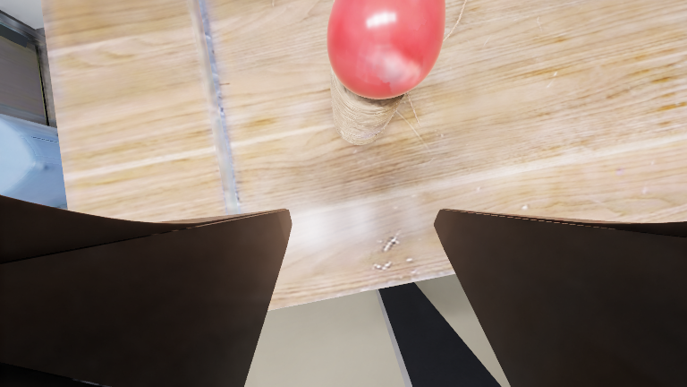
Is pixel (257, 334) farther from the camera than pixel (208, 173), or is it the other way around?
Pixel (208, 173)
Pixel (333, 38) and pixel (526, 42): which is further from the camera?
Pixel (526, 42)
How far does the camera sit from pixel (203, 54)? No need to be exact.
29cm
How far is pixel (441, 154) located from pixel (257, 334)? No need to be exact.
27cm
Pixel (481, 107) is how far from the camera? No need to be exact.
28cm
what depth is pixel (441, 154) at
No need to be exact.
27cm
